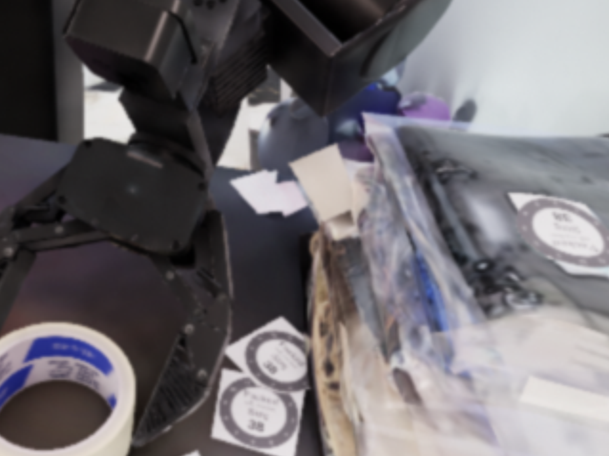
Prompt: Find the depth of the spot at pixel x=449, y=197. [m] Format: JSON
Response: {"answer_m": 0.400}

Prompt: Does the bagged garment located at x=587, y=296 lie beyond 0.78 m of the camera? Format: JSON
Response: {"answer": false}

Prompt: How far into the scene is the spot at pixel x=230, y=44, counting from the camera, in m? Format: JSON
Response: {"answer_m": 0.353}

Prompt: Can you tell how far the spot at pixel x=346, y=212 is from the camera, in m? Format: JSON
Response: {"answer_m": 0.476}

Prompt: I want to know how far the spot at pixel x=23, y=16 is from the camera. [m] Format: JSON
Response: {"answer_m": 0.857}

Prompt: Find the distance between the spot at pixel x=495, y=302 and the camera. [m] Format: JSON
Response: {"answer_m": 0.330}

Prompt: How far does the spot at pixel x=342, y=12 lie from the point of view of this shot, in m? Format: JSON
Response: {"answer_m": 0.374}

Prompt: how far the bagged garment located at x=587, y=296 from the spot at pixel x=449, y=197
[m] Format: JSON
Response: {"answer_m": 0.097}

